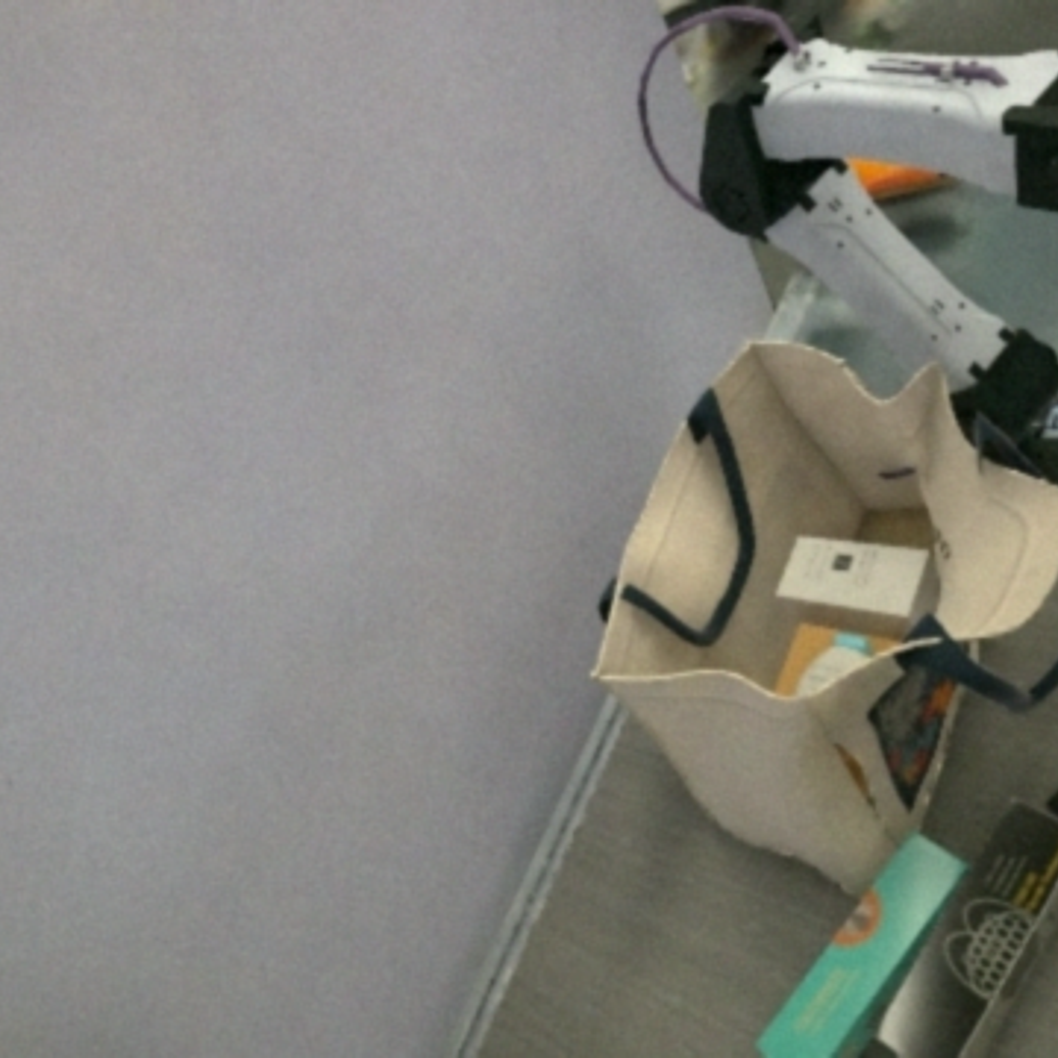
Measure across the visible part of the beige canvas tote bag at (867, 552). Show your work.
Physical size ≈ 31.5 cm
Edges: (673, 763), (989, 420)
Apparent size = √((989 - 673)² + (763 - 420)²) = 466 px
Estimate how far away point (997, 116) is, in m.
0.465
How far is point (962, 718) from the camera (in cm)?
67.7
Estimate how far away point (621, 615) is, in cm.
59.3
